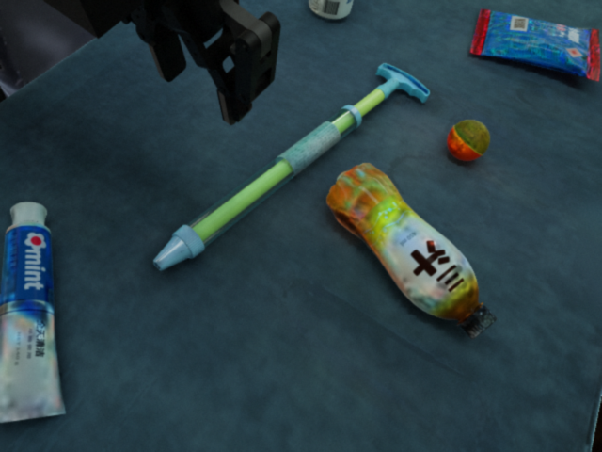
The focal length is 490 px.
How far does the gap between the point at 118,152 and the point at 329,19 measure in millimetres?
377

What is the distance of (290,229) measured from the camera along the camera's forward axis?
1.685 ft

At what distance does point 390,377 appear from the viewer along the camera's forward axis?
442 millimetres

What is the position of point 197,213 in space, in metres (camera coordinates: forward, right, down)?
(0.508, -0.108, -0.013)

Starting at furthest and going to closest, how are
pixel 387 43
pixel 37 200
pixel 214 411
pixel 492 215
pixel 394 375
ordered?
1. pixel 387 43
2. pixel 492 215
3. pixel 37 200
4. pixel 394 375
5. pixel 214 411

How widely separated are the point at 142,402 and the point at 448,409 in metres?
0.26

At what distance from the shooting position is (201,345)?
17.09 inches

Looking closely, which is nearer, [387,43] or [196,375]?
[196,375]

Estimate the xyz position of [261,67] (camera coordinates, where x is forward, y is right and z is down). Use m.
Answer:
(0.285, -0.023, -0.092)

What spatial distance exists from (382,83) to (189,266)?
369 millimetres

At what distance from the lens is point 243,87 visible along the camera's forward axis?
0.976 feet

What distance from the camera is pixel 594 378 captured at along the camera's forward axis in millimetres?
470

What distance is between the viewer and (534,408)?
44.6 centimetres

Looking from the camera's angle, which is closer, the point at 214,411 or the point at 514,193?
the point at 214,411

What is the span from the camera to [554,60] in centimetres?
70.1

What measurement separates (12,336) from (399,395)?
32.4 centimetres

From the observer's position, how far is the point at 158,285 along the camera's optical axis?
1.505ft
